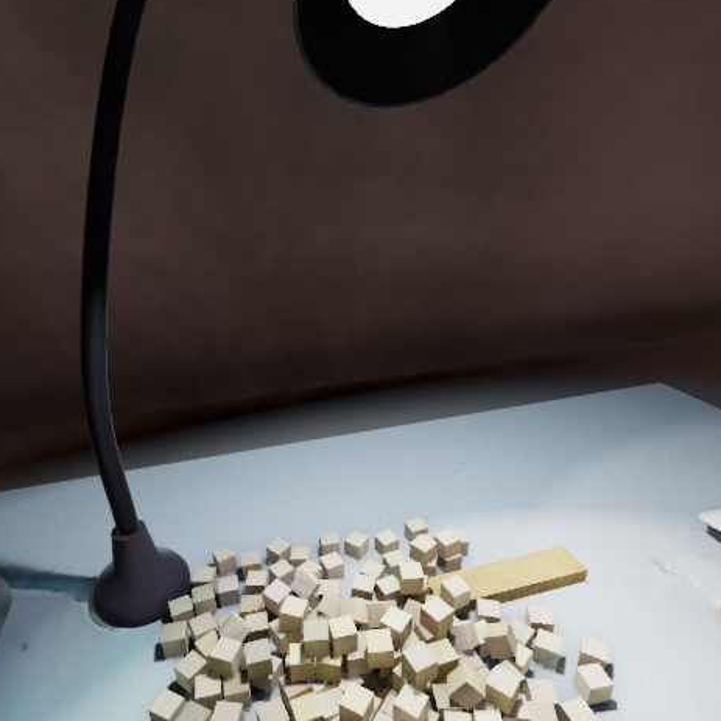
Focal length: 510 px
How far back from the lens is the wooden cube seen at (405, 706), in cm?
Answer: 17.5
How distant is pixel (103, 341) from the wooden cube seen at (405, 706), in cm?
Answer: 18.8
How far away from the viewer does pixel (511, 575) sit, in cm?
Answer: 25.2
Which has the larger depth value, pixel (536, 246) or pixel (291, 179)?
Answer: pixel (536, 246)
